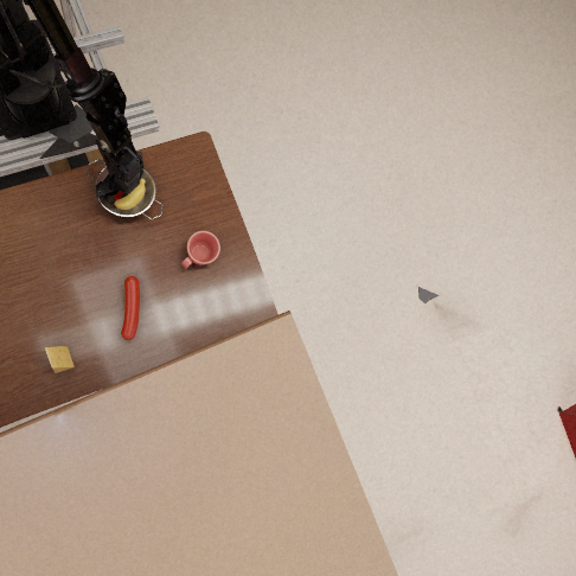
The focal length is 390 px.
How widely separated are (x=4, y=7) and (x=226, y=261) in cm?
47.8

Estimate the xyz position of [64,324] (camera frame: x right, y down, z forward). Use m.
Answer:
(-0.404, 0.062, 0.621)

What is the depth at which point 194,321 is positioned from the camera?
713 millimetres

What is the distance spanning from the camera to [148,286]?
68.9 cm

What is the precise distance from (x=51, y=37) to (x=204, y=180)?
368 mm

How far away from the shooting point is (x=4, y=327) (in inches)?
22.90

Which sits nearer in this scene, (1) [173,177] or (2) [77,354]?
(2) [77,354]

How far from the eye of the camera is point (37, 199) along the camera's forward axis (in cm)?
63.7

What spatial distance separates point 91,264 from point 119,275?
52 millimetres

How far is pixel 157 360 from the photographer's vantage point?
674 mm

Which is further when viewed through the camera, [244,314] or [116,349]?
[244,314]

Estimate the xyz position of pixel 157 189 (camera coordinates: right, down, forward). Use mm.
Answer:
(-259, -185, 724)

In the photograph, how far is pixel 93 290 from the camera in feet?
2.130

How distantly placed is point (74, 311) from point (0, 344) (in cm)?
13.6

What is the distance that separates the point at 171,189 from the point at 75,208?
18.1 centimetres

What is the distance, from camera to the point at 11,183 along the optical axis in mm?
875

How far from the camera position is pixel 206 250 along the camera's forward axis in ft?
2.430

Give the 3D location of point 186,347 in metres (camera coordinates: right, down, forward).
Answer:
(-0.199, 0.112, 0.699)

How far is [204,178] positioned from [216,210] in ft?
0.215

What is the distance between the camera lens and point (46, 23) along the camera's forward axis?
39.0 centimetres
